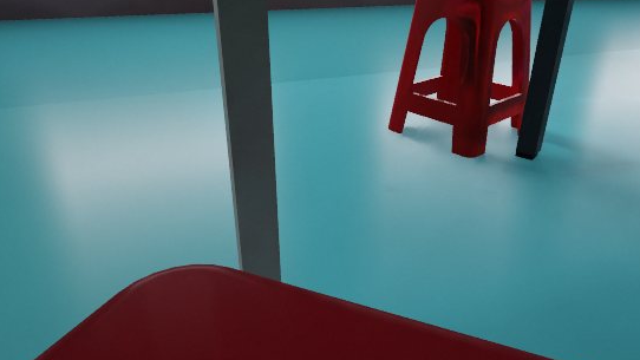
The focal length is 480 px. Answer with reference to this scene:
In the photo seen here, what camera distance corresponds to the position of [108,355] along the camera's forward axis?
0.440 feet

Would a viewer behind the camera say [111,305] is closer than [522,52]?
Yes

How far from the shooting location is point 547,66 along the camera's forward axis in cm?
125.8

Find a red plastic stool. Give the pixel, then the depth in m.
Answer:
(477, 23), 1.291 m

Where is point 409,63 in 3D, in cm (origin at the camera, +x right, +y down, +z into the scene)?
(28.0, -36.7, 148.8)

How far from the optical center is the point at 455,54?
1.684m

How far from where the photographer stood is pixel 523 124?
135.1 cm

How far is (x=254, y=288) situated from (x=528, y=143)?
1.362 meters

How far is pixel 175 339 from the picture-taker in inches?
5.48

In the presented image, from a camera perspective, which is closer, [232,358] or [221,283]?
[232,358]

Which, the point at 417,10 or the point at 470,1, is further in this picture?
the point at 417,10

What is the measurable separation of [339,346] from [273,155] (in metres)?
0.548

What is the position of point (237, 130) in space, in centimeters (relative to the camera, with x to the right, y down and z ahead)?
(-10.9, -6.6, 63.9)

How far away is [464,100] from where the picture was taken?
136.2 cm

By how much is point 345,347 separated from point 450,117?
1.347 meters

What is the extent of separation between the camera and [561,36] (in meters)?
1.215

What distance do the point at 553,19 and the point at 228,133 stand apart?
3.224ft

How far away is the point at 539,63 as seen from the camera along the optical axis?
1268mm
